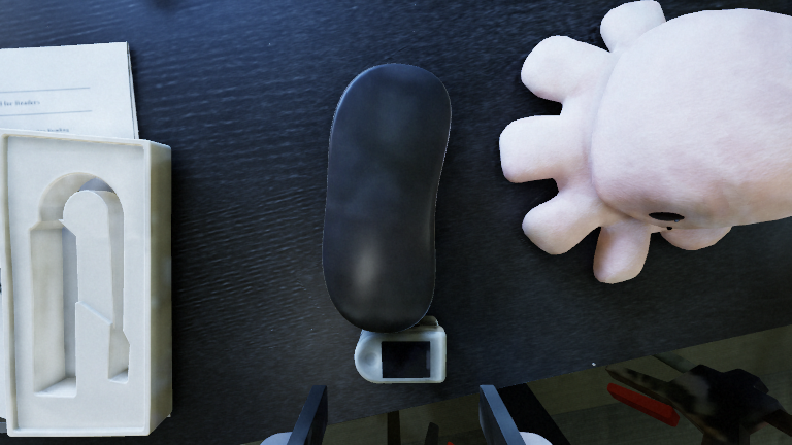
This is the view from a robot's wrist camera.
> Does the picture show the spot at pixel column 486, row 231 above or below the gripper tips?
Above
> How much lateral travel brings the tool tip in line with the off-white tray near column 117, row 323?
Left: 7.9 inches
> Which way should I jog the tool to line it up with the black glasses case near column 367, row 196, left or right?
Left
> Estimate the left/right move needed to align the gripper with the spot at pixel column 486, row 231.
Right: 2.6 inches
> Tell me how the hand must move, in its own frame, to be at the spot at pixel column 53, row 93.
Left: 9.9 inches; up: 7.2 inches; forward: 2.3 inches
